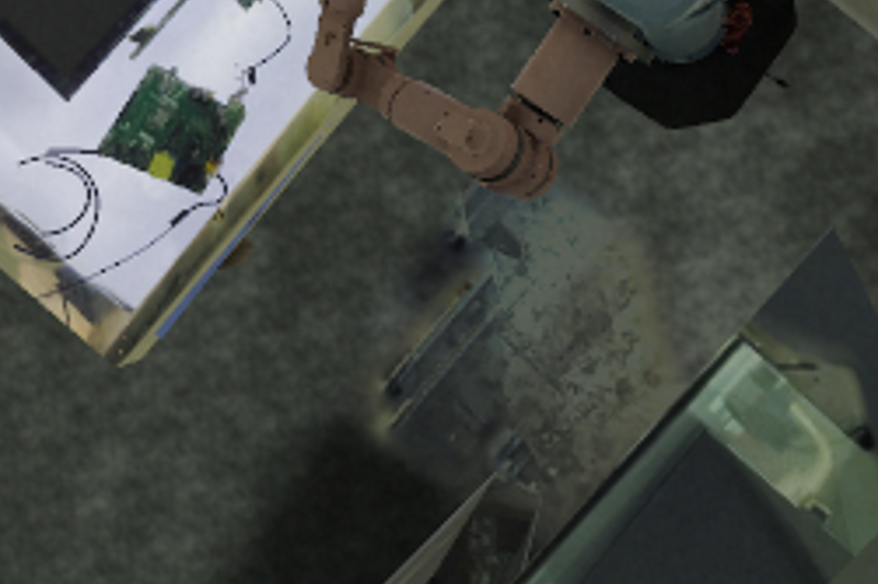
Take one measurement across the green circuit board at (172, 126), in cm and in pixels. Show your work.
Actual size ≈ 18.5 cm
Opposite edges: (124, 105), (226, 150)
Size in pixels = √((226 - 124)² + (150 - 105)²) = 111 px
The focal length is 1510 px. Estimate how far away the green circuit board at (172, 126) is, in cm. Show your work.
Depth = focal length × actual size / size in pixels = 1510 × 18.5 / 111 = 251.7 cm
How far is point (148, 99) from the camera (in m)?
2.460
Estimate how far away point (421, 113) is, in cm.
207.9
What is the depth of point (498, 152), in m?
1.880
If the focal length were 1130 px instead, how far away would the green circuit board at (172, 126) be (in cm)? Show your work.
Depth = focal length × actual size / size in pixels = 1130 × 18.5 / 111 = 188.3 cm
